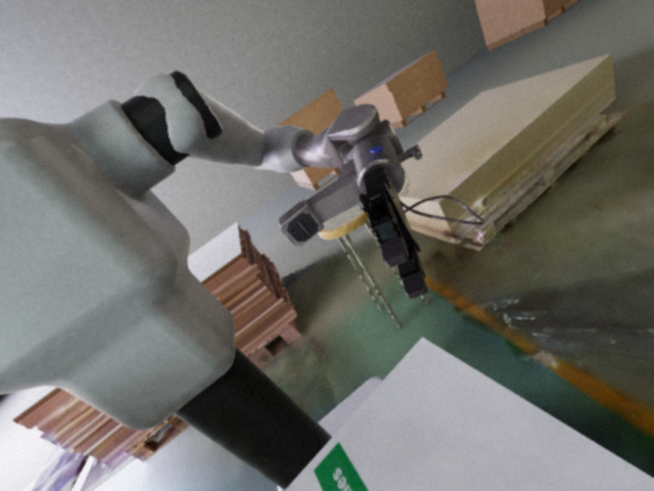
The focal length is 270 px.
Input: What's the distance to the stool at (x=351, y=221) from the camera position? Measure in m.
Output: About 1.132m
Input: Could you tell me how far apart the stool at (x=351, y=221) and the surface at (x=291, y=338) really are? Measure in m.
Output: About 0.995m
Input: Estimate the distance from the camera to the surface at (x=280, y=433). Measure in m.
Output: About 0.481m
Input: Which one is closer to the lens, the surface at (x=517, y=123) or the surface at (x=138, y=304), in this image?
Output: The surface at (x=138, y=304)
